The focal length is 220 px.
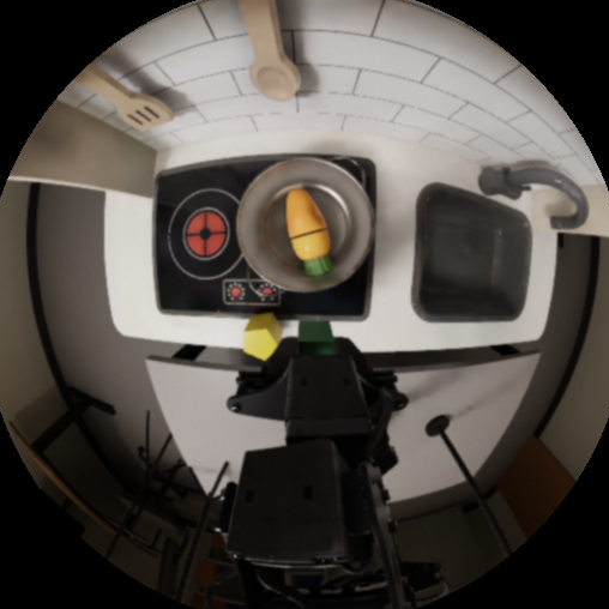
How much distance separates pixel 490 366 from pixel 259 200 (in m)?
0.613

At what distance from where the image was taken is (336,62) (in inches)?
3.59

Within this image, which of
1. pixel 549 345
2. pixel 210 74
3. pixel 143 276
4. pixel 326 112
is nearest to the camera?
pixel 210 74

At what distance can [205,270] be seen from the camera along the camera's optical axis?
9.54 inches

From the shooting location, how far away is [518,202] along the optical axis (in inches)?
8.18

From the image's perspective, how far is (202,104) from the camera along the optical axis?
0.134m

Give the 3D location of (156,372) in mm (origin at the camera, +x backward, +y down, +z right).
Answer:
(-422, 157, -344)

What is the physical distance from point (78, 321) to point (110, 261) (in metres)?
1.299

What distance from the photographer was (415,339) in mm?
265

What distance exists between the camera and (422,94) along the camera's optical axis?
0.108 m

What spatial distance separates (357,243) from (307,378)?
0.543ft

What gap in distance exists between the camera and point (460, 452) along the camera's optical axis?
0.497 m

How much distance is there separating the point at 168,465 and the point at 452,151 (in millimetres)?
2125

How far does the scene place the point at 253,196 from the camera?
18.7 cm

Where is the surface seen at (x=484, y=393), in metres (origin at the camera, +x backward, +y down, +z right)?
(-0.432, 0.243, 0.490)

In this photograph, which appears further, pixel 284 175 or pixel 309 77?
pixel 284 175

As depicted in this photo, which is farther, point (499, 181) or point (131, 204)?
point (131, 204)
